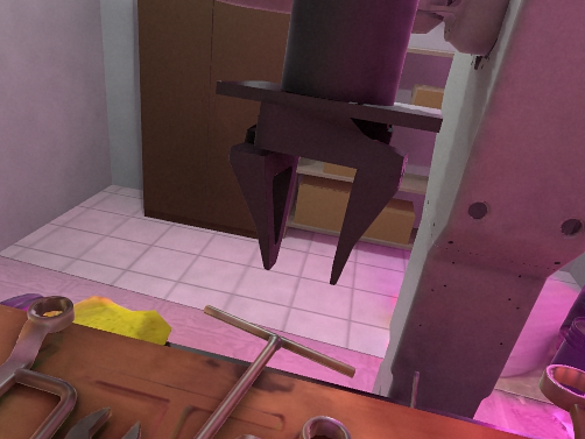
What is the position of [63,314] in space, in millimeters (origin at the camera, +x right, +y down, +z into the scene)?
(-149, 62, 269)

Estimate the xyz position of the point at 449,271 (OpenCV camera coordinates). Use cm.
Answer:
(25.6, 8.8, 73.1)

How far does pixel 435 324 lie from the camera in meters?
0.774

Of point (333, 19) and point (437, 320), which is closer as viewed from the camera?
point (333, 19)

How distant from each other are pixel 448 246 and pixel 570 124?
22.3cm

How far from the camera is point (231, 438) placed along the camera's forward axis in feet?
0.768

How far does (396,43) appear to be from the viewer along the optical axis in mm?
198

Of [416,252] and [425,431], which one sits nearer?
[425,431]

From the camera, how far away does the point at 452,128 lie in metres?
0.751

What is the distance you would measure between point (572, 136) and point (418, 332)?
1.291 ft

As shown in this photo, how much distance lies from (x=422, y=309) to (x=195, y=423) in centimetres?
59.9

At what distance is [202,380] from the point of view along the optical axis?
26.9 centimetres

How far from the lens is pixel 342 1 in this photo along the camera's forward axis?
0.610ft

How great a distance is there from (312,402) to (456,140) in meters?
0.553

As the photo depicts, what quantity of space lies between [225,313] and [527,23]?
0.480 m

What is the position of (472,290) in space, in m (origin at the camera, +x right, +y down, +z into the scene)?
(0.296, 0.119, 0.737)

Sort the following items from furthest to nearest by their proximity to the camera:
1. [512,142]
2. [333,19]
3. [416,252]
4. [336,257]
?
[416,252] → [512,142] → [336,257] → [333,19]

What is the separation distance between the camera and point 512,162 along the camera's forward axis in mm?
590

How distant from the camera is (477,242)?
65.7cm

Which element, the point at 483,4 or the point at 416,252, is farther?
the point at 416,252

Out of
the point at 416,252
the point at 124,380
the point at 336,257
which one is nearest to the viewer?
the point at 336,257

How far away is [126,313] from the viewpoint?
729 mm

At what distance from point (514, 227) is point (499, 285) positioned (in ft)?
0.470
